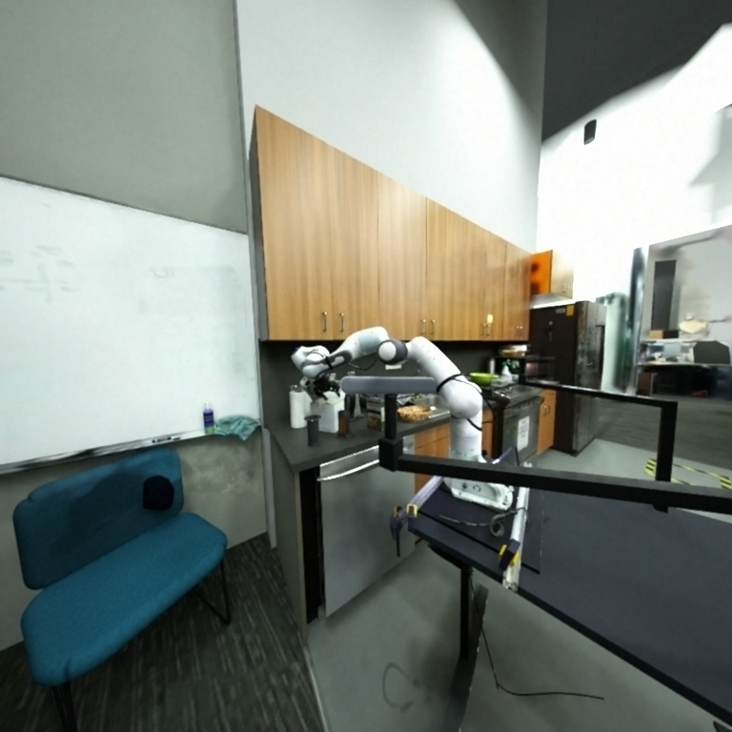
What's the distance from my viewpoint to the blue chair located at column 82, row 536 (millimeters)? 875mm
Estimate depth: the cabinet door located at column 361, row 235. In millimeters, please. 1313mm
From this vantage point, how far off is pixel column 252, row 640 (millimeters)? 976mm
